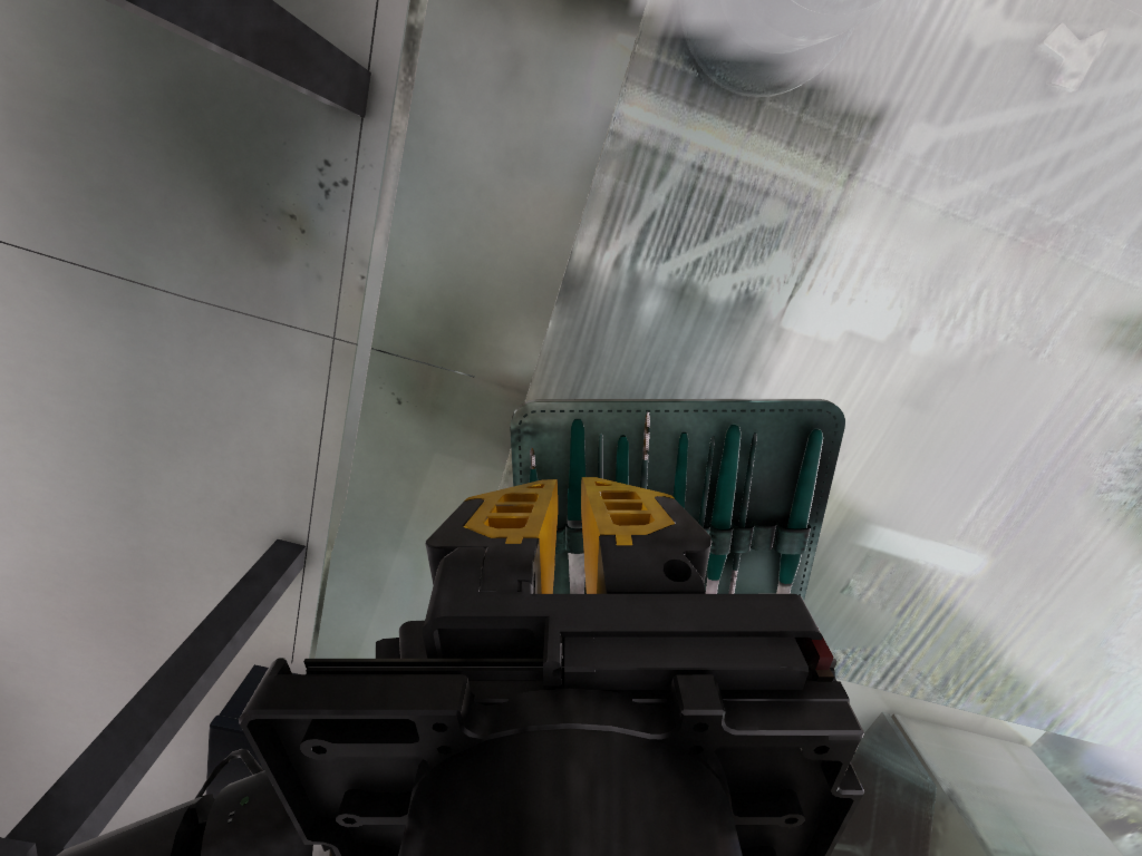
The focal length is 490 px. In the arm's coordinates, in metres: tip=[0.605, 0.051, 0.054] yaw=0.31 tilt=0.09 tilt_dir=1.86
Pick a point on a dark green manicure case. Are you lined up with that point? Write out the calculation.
Dark green manicure case: at (760, 561)
Where the gripper would land: (570, 464)
Gap right in the image ~ 0.084 m
Gap up in the image ~ -0.049 m
Image right, in the arm's axes = (cos(yaw), sin(yaw)) = (cos(0.31), sin(0.31)) = (0.952, 0.305)
Image up, in the arm's axes = (-sin(yaw), cos(yaw)) = (-0.305, 0.952)
Move = gap right * image right + gap up * image up = 0.084 * (0.952, 0.305) + (-0.049) * (-0.305, 0.952) = (0.095, -0.021) m
Goal = tip + move = (0.605, 0.051) + (0.095, -0.021) = (0.700, 0.030) m
Distance to move = sqrt(0.095**2 + (-0.021)**2) = 0.097 m
Lined up (within 0.02 m)? 0.097 >= 0.02, so no
